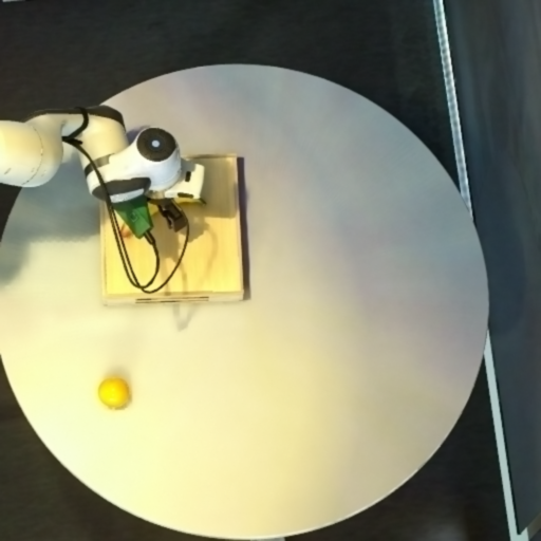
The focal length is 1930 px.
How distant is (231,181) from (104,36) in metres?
1.089

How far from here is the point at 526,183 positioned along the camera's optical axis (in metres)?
4.116

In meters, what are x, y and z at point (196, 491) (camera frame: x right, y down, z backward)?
(-0.146, 0.432, -3.765)

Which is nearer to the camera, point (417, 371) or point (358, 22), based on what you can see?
point (417, 371)

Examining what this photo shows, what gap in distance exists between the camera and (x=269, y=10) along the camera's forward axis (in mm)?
4909

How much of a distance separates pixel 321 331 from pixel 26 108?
1.267 m

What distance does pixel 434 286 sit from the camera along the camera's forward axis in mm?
3925

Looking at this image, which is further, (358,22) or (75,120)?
(358,22)

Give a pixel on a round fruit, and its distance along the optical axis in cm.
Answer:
[118,394], 376.3 cm

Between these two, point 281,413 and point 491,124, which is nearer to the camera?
point 281,413

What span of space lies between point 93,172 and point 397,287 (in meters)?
0.738

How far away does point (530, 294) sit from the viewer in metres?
4.164

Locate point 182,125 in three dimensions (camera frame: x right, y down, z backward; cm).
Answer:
(-18.3, -30.2, -400.0)

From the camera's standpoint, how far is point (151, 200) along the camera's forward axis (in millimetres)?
3680

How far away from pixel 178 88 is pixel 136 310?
0.491 m

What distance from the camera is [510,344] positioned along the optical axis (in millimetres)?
4426

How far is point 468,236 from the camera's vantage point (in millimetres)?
3963

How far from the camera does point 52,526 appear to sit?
14.687 feet
